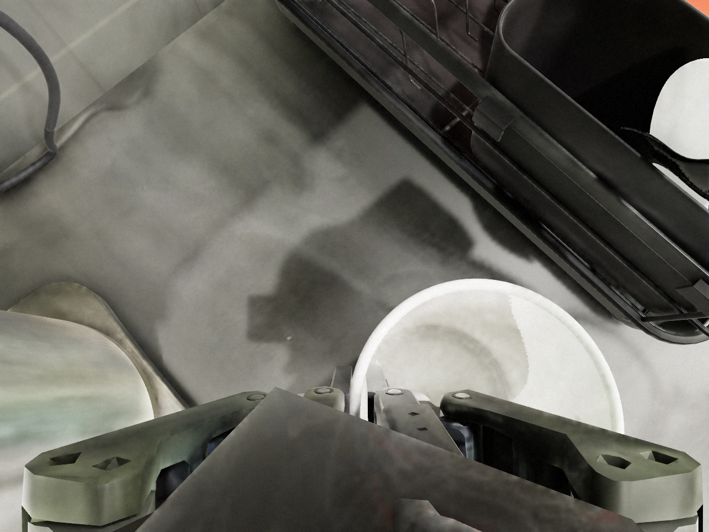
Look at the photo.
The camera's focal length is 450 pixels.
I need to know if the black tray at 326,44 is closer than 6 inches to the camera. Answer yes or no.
no

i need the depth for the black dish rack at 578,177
approximately 7.3 inches

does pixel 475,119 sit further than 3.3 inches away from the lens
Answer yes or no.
yes

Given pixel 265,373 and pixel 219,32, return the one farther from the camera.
pixel 219,32

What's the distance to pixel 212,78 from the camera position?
approximately 13.4 inches

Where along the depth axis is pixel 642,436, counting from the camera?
approximately 10.7 inches

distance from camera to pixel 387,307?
approximately 11.5 inches

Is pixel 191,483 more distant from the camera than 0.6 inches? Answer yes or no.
yes

